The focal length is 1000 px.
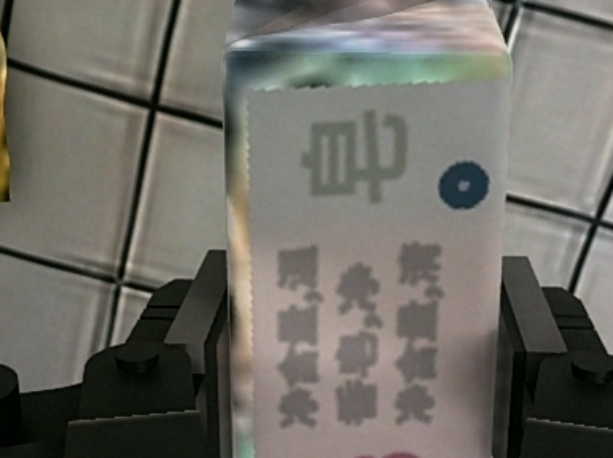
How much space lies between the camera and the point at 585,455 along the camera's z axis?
0.286ft

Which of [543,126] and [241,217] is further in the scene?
[543,126]

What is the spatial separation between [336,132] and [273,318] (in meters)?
0.03

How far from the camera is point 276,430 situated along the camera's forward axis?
13.5 centimetres

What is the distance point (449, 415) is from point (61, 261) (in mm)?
149

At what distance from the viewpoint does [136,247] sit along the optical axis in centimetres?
25.3

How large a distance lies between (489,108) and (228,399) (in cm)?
5.1

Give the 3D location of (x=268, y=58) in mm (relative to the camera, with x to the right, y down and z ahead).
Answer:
(-4, -20, 119)

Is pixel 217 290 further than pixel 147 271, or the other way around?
pixel 147 271

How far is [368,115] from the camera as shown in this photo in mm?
120

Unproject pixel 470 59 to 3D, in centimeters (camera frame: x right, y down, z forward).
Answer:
(1.9, -2.0, 11.7)

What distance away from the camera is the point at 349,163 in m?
0.12

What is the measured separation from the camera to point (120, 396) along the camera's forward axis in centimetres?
10.9

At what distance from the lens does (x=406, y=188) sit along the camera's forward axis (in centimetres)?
12.2

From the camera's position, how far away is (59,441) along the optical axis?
0.362 ft

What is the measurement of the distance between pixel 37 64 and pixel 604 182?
0.454 ft

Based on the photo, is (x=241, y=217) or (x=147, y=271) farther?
(x=147, y=271)

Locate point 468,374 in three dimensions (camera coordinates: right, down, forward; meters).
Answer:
(0.021, 0.019, 0.130)

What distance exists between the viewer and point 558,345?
0.12m

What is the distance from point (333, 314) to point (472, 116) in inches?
1.21
